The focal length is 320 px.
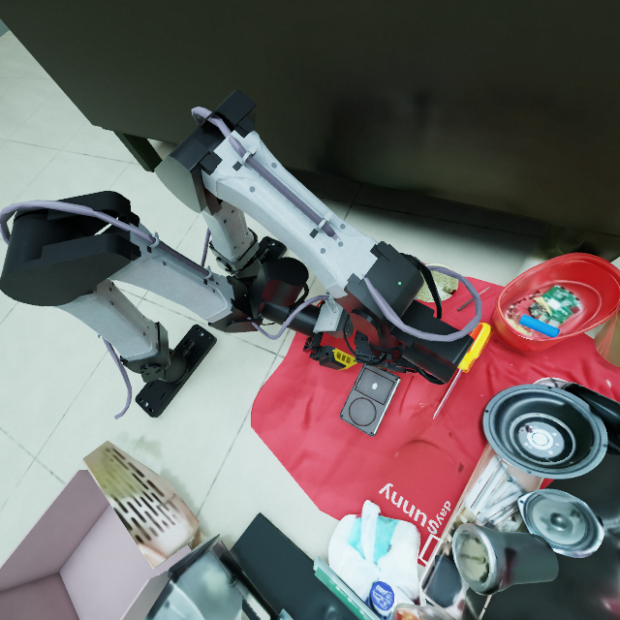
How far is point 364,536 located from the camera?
0.47m

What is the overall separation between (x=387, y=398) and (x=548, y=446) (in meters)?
0.23

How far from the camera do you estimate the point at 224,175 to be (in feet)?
0.94

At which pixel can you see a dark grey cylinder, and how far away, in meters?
[531, 558], 0.366 meters

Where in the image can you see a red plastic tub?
(601, 295)

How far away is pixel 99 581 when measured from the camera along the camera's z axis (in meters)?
0.54

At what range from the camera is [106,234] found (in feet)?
1.04

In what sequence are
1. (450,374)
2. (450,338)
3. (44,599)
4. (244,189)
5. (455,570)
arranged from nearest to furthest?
(244,189) < (450,338) < (450,374) < (455,570) < (44,599)

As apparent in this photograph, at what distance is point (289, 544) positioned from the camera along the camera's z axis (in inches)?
19.34

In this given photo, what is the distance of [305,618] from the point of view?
45.0 cm

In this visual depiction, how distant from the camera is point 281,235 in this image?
32.0 cm

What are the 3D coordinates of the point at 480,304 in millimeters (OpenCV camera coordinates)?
(188, -6, 353)

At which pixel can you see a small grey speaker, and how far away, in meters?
[574, 521], 0.392 meters

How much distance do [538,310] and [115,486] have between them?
2.447ft

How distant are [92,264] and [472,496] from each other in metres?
0.56

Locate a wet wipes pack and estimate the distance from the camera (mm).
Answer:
[373, 573], 445 mm

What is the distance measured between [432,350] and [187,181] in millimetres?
298

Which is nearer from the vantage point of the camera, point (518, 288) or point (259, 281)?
point (259, 281)

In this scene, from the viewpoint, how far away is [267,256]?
73.4 cm

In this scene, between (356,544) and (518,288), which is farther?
(518,288)

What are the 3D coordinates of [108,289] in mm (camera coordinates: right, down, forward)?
(-259, -27, 409)
